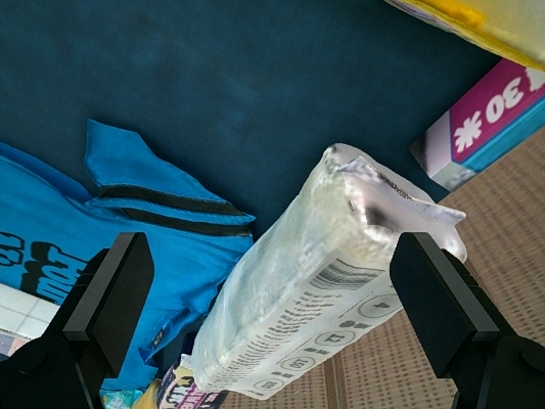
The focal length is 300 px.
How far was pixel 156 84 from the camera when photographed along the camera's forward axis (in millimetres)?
193

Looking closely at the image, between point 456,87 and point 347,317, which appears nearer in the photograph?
point 456,87

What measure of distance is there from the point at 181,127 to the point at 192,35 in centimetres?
6.1

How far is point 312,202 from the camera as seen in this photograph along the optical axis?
188 millimetres

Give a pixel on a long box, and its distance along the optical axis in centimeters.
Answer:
(453, 147), 18.1 centimeters

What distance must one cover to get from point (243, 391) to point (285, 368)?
3.26 inches

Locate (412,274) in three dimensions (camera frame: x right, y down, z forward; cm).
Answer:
(4.3, 2.2, 9.5)

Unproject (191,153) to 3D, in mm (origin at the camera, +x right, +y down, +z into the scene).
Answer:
(-62, -39, 226)

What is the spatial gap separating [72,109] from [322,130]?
179 mm

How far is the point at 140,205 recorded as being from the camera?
24.9 centimetres

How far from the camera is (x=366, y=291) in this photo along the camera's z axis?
0.686 ft

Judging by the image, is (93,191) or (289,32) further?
(93,191)

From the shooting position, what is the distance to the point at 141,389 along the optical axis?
0.56m

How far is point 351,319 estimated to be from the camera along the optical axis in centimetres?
23.7

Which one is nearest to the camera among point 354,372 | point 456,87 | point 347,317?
point 456,87

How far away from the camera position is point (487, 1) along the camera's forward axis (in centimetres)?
10.5

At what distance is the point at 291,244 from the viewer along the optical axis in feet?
0.66

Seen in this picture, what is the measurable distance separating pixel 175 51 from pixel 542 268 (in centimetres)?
98.8
